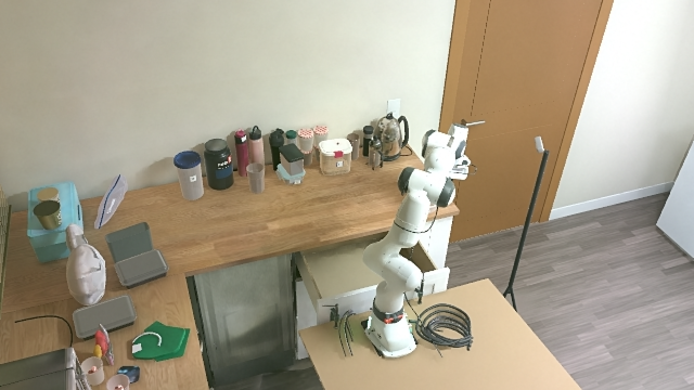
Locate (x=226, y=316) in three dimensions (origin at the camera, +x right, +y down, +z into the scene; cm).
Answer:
(-55.4, 55.9, 280.8)

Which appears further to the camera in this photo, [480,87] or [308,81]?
[480,87]

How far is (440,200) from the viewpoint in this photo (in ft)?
7.41

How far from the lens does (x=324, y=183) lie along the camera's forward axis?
3.04 metres

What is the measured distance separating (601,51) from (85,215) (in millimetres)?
2872

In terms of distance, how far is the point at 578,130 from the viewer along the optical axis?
3.81 m

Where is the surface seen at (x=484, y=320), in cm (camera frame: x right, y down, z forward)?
(57.6, 52.6, 257.3)

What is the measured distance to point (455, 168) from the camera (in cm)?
276.6

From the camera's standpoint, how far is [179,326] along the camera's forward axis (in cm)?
232.7

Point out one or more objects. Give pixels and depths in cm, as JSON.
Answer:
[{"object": "clear plastic bag", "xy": [106, 211], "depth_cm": 273.1}, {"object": "steel electric kettle", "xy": [390, 152], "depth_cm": 315.9}, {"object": "dishwasher door", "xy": [252, 311], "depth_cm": 284.5}, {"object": "grey-green open box", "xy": [116, 242], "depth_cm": 248.8}, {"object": "olive-gold cup", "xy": [49, 212], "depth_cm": 246.3}, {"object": "blue-lidded container", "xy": [191, 187], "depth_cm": 286.6}]

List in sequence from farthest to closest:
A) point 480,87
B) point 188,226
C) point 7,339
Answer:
point 480,87, point 188,226, point 7,339

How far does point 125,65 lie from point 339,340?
4.788ft

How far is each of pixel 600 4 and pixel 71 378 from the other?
303.0 cm

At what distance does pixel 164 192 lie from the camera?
9.715ft

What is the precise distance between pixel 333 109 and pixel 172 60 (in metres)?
0.83

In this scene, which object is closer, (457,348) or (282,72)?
(457,348)

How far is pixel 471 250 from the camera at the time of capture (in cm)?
398.8

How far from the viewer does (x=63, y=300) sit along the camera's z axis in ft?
7.93
